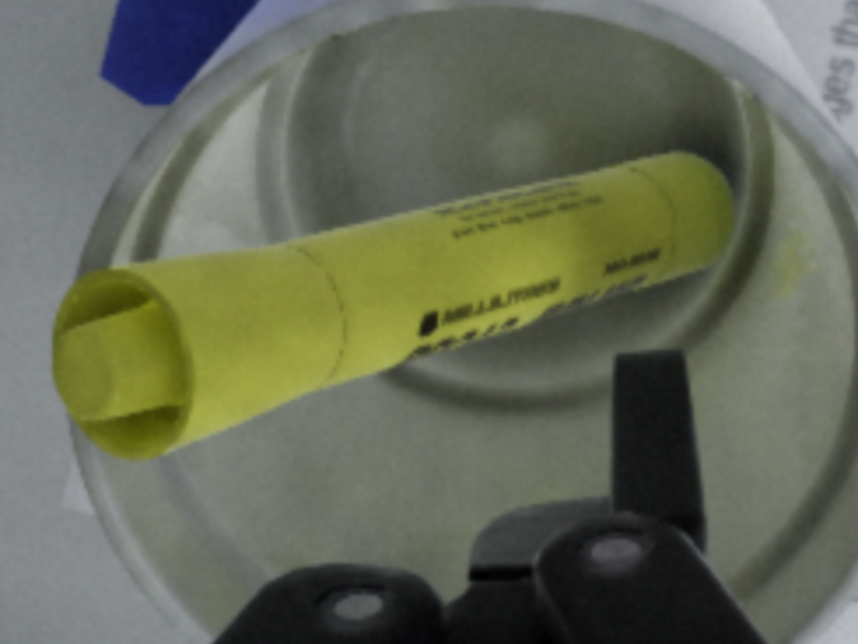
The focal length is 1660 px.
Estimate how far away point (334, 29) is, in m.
0.156
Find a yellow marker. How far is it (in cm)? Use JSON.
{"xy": [436, 306], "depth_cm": 18.6}
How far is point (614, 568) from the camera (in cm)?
11.9
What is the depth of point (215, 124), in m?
0.173
